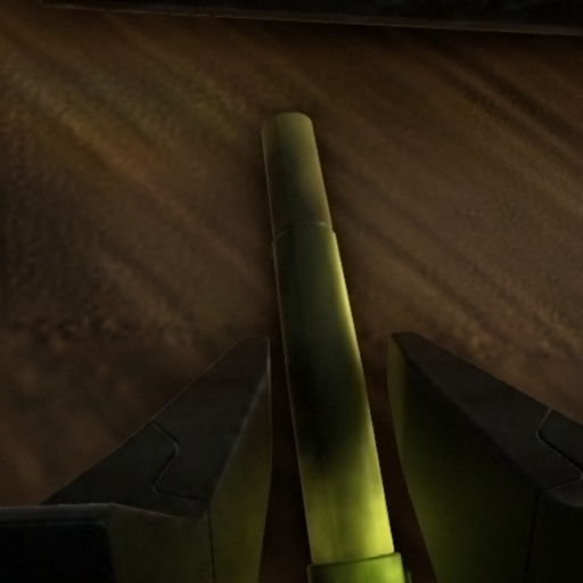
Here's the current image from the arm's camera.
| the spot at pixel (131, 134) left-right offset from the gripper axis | 3.7 centimeters left. |
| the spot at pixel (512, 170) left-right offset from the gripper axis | 3.9 centimeters right. |
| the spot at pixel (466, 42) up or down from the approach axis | Up. |
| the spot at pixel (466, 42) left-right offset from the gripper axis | 3.3 centimeters right. |
